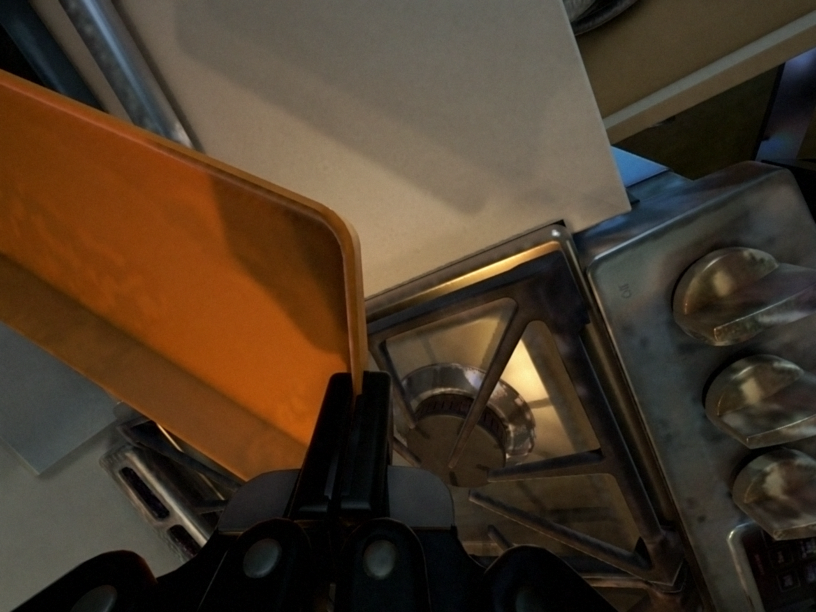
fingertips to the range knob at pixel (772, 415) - 22.5 cm.
